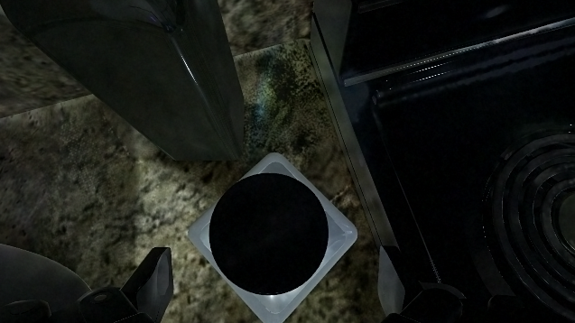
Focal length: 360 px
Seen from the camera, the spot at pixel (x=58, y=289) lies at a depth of 0.244 m.
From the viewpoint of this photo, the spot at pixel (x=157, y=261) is 0.134 m away.
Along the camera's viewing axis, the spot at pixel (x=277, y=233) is 0.163 m out.
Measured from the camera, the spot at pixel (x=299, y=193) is 0.168 m away.
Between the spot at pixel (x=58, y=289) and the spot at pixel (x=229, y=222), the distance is 0.163 m.
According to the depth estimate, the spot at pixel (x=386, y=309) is 0.135 m from the camera.
